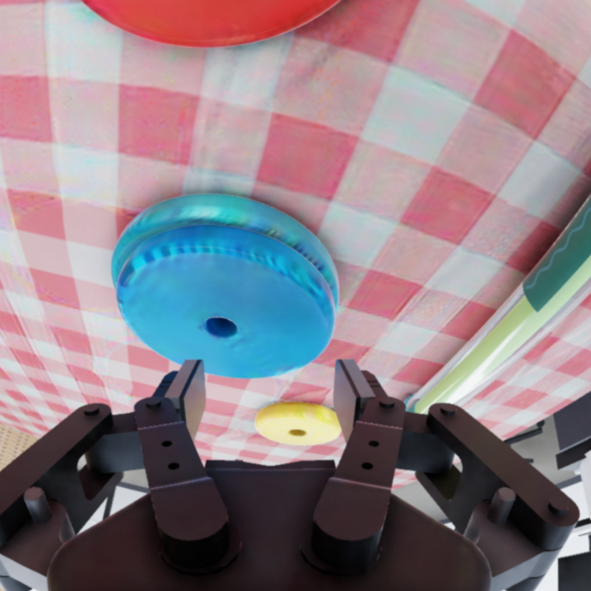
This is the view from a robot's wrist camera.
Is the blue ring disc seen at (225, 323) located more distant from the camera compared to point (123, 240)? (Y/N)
Y
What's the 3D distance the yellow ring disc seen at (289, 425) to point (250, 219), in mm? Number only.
214
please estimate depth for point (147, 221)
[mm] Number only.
151
